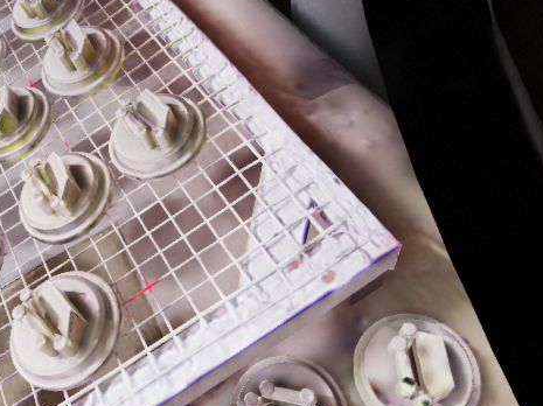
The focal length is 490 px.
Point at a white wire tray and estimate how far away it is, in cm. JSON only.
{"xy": [315, 286], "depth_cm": 25.1}
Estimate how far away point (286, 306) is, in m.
0.25
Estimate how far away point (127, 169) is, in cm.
31.0
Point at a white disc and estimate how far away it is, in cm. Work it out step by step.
Location: (58, 356)
Opposite edges: (67, 271), (67, 389)
Span in pixels = 389 − 271 = 118 px
True span ≈ 6.4 cm
Distance from the camera = focal length × true span ÷ span in pixels = 490 × 6.4 ÷ 118 = 26.6 cm
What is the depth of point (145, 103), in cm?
30.5
